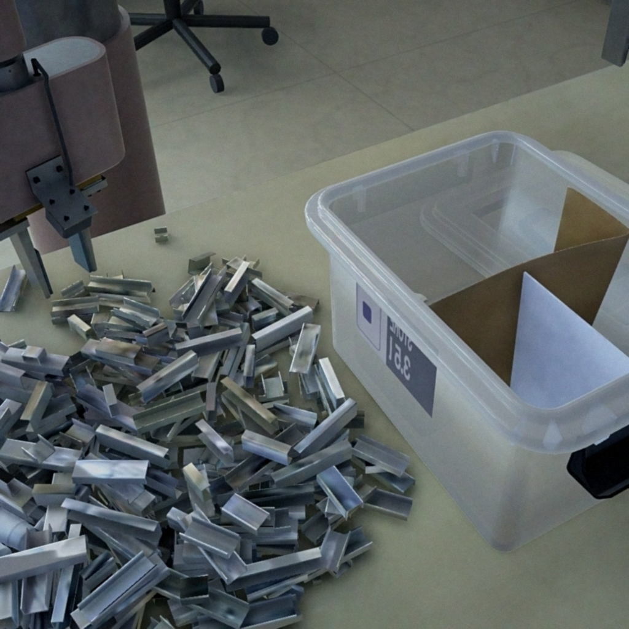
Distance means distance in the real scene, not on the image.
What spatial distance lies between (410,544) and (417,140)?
447mm

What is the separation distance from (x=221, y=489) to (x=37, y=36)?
0.547 metres

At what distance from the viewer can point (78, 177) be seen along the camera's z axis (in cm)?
55.4

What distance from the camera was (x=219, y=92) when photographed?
2412 mm

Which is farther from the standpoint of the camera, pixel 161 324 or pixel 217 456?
pixel 161 324

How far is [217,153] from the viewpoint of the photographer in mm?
2169

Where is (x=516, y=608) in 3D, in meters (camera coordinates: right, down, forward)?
(0.110, 0.161, 0.427)

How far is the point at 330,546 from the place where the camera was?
441mm

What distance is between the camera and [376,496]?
0.479 metres

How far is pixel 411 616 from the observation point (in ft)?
1.394

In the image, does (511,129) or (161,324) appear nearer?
(161,324)

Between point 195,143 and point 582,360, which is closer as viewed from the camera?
point 582,360

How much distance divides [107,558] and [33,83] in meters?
0.296

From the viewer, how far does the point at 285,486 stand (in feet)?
1.477

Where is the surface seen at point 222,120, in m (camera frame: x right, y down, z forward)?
(-0.271, -0.571, 2.298)

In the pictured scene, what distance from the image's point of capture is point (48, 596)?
402mm

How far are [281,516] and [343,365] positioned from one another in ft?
0.467
